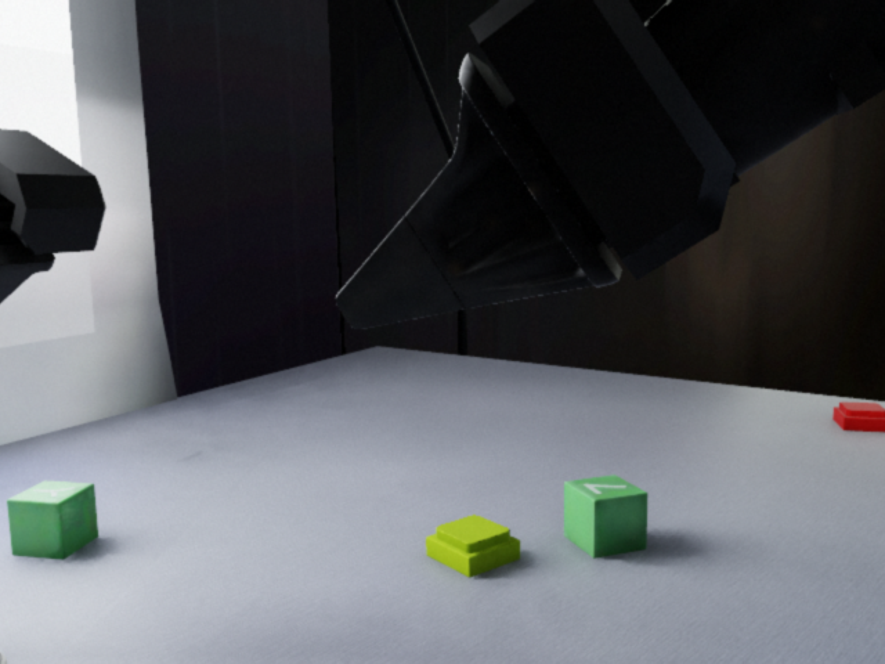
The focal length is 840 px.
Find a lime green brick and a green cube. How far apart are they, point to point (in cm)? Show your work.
Lime green brick: pixel (454, 547), depth ≈ 38.5 cm
Green cube: pixel (54, 522), depth ≈ 40.0 cm
Gap across the image ≈ 19.0 cm
Depth gap = 40.0 − 38.5 = 1.5 cm
Distance = √(gap across the image² + depth gap²) = √(19.0² + 1.5²) = 19.1 cm
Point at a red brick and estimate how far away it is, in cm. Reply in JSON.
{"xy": [842, 415], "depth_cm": 59.9}
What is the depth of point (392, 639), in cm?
32.4
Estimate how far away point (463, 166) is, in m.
0.200
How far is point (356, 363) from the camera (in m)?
0.884
